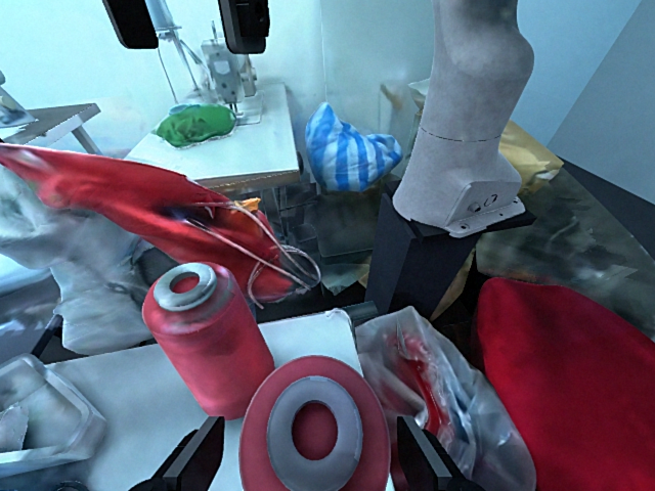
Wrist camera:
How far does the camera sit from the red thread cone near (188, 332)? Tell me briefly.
Maybe 13.2 centimeters.

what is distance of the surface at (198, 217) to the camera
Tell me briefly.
About 29.8 centimeters from the camera.

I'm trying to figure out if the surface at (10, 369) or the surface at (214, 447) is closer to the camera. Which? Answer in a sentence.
It's the surface at (214, 447).

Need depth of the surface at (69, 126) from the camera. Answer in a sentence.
It's roughly 96.2 centimeters from the lens.

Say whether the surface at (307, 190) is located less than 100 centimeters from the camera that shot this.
No

